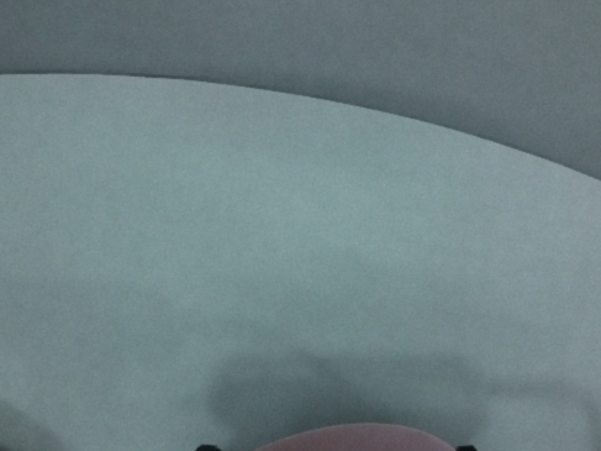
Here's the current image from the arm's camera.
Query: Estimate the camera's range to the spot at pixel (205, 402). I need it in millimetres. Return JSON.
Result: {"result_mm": 122}
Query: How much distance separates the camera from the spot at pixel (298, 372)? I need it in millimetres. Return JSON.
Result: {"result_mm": 123}
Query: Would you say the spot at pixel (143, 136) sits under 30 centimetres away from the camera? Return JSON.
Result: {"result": true}
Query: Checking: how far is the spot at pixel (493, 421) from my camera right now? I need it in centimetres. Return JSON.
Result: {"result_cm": 11.1}
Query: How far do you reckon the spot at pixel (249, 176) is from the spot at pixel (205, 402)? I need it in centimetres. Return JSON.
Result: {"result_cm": 8.3}
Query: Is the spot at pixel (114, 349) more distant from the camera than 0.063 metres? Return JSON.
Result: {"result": true}
